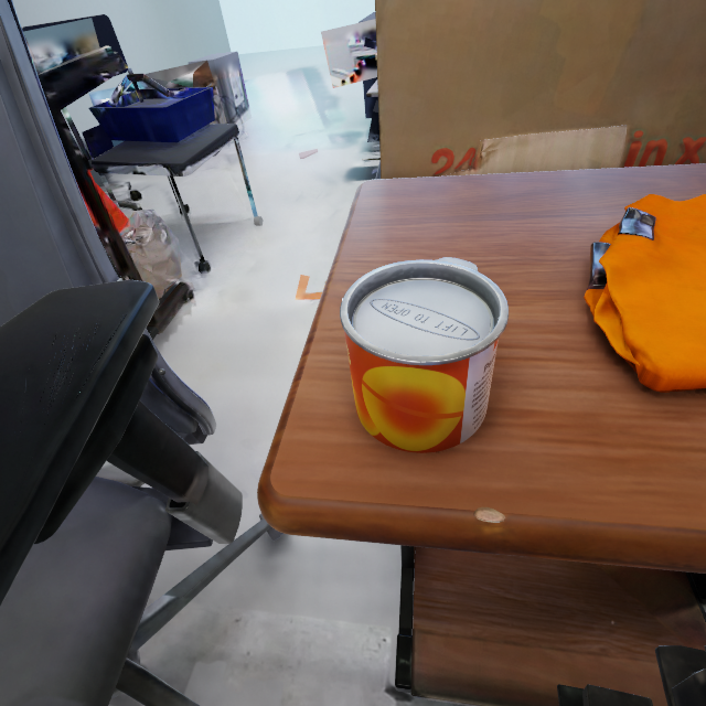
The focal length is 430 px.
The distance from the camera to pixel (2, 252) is 365 mm.
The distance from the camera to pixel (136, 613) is 374 mm.
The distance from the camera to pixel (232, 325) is 1550 mm.
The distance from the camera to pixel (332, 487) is 180 mm.
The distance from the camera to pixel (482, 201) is 361 mm.
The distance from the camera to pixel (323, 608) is 829 mm.
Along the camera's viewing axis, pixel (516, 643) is 706 mm out.
